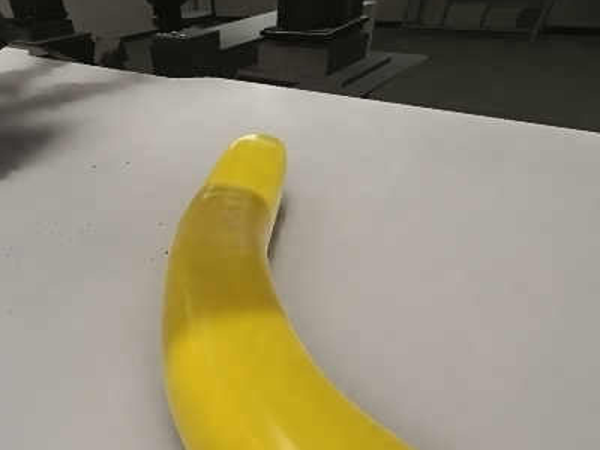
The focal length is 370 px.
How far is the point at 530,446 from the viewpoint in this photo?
0.103 m

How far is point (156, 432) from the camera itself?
0.087 metres

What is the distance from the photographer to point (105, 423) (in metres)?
0.086

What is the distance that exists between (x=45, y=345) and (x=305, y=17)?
0.389m

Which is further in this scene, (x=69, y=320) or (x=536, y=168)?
(x=536, y=168)

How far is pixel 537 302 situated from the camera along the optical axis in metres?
0.149

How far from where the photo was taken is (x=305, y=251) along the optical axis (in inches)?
6.33

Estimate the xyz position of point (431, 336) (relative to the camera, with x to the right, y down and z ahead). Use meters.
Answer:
(0.039, 0.037, 0.129)

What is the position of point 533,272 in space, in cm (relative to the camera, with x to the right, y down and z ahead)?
(8.1, 2.0, 16.3)

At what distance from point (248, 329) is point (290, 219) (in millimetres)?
106

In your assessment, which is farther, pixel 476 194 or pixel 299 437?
pixel 476 194

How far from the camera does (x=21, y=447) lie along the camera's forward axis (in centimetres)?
7.6

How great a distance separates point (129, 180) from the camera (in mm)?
202

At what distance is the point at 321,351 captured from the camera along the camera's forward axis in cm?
11.8

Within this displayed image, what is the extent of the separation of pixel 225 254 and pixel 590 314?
12.3 cm

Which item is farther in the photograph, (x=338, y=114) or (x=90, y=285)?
(x=338, y=114)

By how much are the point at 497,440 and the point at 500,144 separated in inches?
7.92
